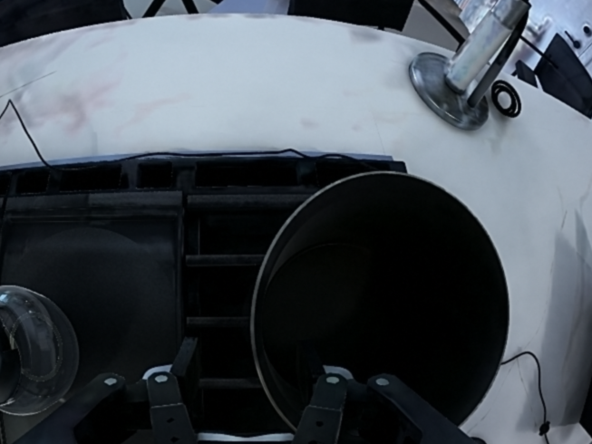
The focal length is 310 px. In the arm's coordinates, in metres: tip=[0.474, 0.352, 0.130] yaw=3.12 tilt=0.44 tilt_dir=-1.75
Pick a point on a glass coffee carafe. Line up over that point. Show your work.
Glass coffee carafe: pixel (27, 351)
Spot straight below the gripper: (238, 337)
Error right in the picture ≈ -0.168 m
Error up in the picture ≈ -0.023 m
Picture right, in the arm's axes = (cos(yaw), sin(yaw)) = (cos(3.12), sin(3.12)) = (-1.000, 0.022)
Picture up, in the arm's axes = (-sin(yaw), cos(yaw)) = (-0.022, -1.000)
Move = error right × picture right + error up × picture up = -0.168 × (-1.000, 0.022) + (-0.023) × (-0.022, -1.000) = (0.169, 0.019) m
Target = tip + move = (0.474, 0.352) + (0.169, 0.019) = (0.643, 0.371) m
Length of the move = √(0.169² + 0.019²) = 0.170 m
Lined up already (within 0.02 m)? 0.170 ≥ 0.02, so no
